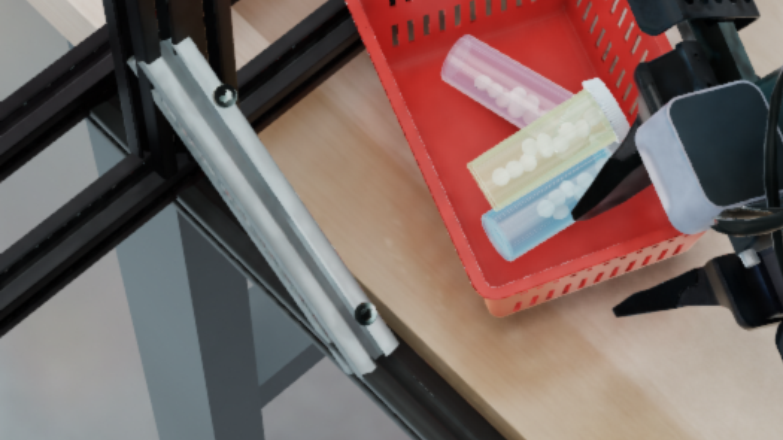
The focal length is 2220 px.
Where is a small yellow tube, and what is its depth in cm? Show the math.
Position in the image: (549, 157)
Edge pixels: (480, 189), (602, 113)
Span in the image = sqrt((602 - 480)**2 + (189 - 113)**2) = 144 px
Physical span ~ 5.7 cm
Depth = focal length * physical span / span in the image = 2220 * 5.7 / 144 = 87.9 cm
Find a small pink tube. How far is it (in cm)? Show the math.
Position in the image: (521, 108)
Edge pixels: (490, 109), (517, 62)
Span in the image = sqrt((517 - 490)**2 + (109 - 62)**2) = 54 px
Physical span ~ 2.2 cm
Depth = focal length * physical span / span in the image = 2220 * 2.2 / 54 = 90.4 cm
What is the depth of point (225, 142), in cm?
83.3
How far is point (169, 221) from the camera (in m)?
1.209
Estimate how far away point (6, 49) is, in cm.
187.0
